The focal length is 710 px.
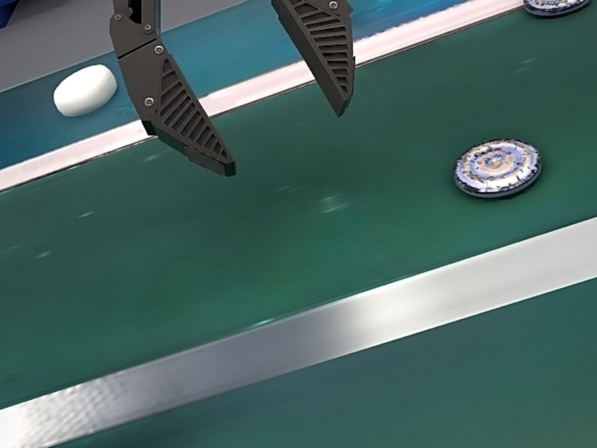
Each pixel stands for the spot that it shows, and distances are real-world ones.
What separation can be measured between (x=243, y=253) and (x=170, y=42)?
1.192 feet

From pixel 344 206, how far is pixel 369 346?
109mm

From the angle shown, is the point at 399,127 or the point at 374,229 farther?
the point at 399,127

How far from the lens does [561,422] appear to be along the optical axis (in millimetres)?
274

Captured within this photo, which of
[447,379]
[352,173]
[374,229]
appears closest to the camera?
[447,379]

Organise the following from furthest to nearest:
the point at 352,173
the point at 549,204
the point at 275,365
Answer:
the point at 352,173 > the point at 549,204 > the point at 275,365

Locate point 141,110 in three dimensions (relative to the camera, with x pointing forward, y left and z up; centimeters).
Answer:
(35.1, 7.7, 5.6)

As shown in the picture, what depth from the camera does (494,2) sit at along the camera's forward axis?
1.781 feet

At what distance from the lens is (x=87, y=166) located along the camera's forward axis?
1.840 ft

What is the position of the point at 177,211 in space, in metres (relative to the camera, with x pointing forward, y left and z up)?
(0.472, 0.080, 0.009)

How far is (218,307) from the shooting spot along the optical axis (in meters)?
0.39

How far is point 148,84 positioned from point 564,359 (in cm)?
23.1

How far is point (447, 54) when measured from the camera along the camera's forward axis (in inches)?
20.09

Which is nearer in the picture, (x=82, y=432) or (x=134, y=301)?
(x=82, y=432)

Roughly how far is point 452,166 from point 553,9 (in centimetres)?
16.7

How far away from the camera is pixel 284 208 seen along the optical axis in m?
0.44

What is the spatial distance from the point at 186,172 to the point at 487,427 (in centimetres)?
29.5

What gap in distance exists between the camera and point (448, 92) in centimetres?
47.4

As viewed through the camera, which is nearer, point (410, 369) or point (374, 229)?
point (410, 369)

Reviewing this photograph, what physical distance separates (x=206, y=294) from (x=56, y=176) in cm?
23.0

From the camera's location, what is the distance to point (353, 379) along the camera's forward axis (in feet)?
1.05

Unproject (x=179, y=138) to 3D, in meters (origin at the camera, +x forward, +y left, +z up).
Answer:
(0.349, 0.058, 0.042)

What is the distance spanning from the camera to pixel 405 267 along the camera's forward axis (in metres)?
0.37
